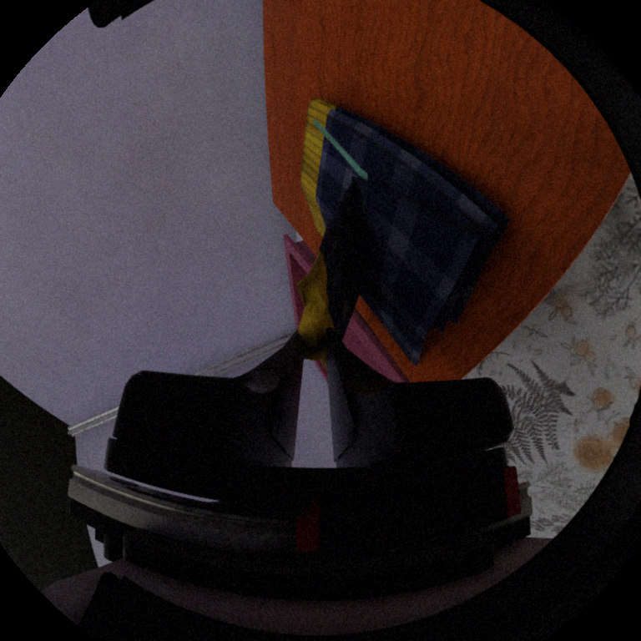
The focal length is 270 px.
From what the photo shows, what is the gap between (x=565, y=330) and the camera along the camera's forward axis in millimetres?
136

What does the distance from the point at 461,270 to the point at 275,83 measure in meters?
0.29

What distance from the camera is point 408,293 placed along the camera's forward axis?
0.469 ft

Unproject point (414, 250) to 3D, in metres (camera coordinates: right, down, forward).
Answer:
(0.047, -0.035, 0.125)

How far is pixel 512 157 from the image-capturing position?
7.7 cm

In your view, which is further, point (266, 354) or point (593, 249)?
point (266, 354)

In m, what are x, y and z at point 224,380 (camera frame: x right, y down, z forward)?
(-0.013, 0.008, 0.035)

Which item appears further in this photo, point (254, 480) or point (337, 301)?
point (337, 301)

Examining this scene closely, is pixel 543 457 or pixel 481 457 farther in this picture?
pixel 543 457

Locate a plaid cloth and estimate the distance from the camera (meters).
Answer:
[431,246], 0.113 meters

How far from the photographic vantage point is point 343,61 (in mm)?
125

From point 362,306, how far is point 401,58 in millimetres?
214

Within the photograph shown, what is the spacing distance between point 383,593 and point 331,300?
162 millimetres

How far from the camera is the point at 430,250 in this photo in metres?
0.11

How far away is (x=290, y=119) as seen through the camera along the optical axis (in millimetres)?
227

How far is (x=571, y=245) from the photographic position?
7.0cm

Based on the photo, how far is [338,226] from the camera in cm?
13.9

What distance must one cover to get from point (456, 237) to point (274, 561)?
0.12 metres
